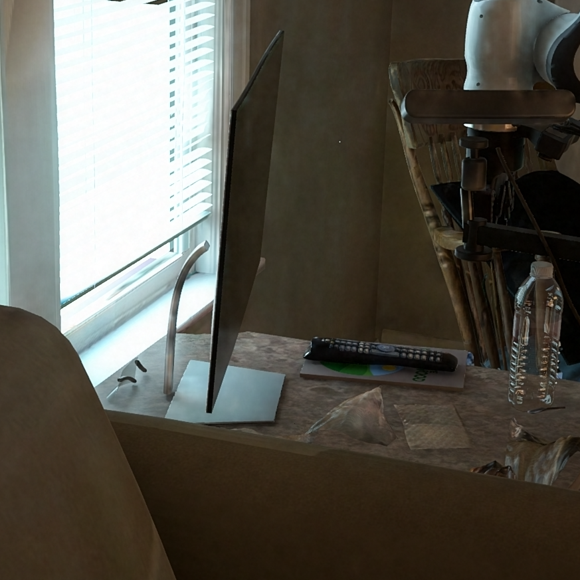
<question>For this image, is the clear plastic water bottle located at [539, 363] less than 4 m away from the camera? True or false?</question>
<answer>True</answer>
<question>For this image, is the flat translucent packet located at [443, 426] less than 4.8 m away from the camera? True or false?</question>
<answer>True</answer>
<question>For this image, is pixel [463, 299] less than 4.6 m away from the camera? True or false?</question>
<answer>True</answer>
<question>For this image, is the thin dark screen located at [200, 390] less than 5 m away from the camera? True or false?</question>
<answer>True</answer>
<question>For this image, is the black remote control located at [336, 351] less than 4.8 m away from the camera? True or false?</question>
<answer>True</answer>
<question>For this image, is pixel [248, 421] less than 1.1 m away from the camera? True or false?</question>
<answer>False</answer>
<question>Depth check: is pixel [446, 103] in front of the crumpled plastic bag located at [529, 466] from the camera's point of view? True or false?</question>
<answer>True</answer>
